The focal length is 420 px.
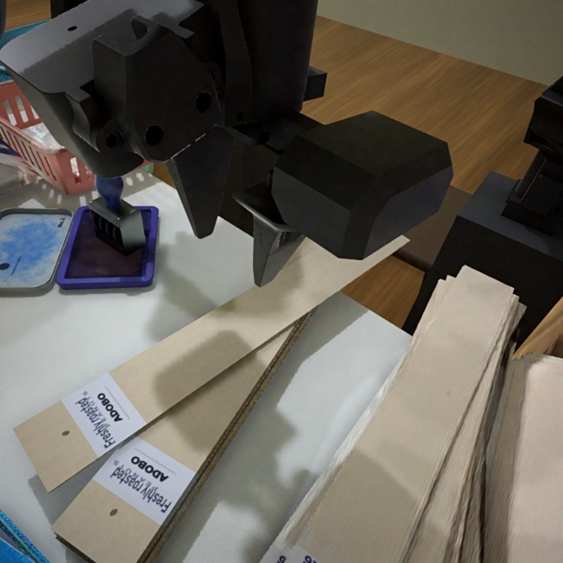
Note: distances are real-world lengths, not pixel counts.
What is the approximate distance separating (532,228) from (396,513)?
0.396 metres

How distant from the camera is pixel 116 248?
14.64 inches

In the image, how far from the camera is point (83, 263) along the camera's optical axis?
1.194ft

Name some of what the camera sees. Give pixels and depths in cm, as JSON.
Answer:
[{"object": "stamp", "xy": [116, 215], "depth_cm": 34.8}, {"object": "fanned card strips", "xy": [402, 424], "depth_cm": 26.1}, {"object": "long beige strip", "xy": [75, 439], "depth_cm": 23.6}]

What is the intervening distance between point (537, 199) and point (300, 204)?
0.429 meters

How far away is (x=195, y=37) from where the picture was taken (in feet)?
0.404

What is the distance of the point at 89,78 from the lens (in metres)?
0.117

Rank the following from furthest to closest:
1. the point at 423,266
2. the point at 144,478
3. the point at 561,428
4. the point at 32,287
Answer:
the point at 423,266, the point at 32,287, the point at 561,428, the point at 144,478

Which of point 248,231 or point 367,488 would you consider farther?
point 248,231

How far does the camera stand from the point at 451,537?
8.73 inches

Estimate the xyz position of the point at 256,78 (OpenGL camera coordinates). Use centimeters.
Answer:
(-0.9, 7.4, -15.5)

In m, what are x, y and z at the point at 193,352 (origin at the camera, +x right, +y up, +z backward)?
(-0.059, -0.048, -0.284)

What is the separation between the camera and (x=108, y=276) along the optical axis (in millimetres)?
356

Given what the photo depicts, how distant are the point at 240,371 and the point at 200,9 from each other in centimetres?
20.8

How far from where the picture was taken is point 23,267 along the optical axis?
359mm

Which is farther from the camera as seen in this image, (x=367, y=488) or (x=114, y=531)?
(x=367, y=488)

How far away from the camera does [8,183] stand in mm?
411

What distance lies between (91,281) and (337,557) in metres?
0.268
